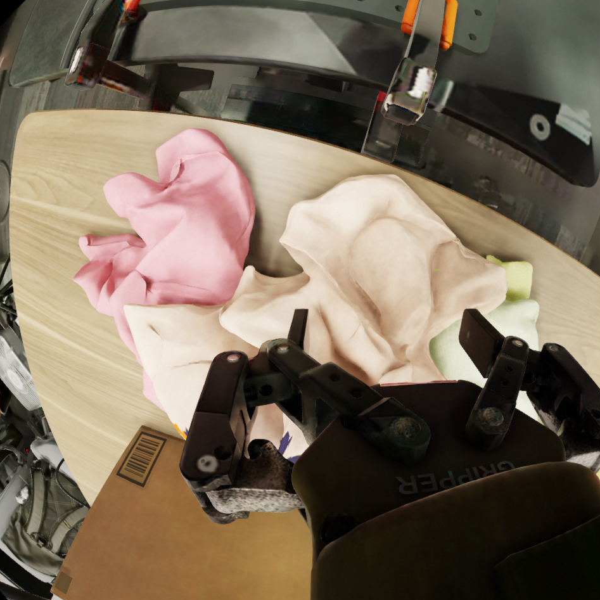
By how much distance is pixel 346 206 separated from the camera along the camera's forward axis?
0.206 metres

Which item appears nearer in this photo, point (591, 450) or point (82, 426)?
point (591, 450)

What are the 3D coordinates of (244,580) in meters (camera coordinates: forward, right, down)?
(0.199, -0.064, 0.269)

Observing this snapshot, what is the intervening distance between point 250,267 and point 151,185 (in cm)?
9.5

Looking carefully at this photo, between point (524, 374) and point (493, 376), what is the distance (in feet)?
0.126

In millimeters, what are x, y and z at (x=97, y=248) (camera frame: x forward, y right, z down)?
(241, -194, -50)

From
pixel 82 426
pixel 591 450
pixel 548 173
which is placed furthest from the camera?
pixel 548 173

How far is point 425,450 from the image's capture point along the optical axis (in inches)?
2.49

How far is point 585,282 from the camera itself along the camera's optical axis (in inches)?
8.64

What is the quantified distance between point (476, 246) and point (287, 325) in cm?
17.8

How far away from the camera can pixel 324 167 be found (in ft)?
0.721

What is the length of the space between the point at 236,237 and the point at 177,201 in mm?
50

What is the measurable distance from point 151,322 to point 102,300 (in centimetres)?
7.5

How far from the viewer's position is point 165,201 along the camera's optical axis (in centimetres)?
18.6

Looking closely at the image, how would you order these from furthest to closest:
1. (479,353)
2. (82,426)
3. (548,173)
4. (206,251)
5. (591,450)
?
(548,173) → (82,426) → (206,251) → (479,353) → (591,450)

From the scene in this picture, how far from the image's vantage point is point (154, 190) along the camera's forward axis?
18.4 centimetres

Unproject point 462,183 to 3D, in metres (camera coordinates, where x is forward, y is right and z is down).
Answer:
(0.799, 0.500, -0.374)

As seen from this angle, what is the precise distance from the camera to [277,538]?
25.2 cm

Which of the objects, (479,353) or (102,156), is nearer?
(479,353)

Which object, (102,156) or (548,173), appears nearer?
(102,156)

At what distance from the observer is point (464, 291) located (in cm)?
20.2

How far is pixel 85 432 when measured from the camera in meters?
0.390

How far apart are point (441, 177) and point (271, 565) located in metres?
0.990
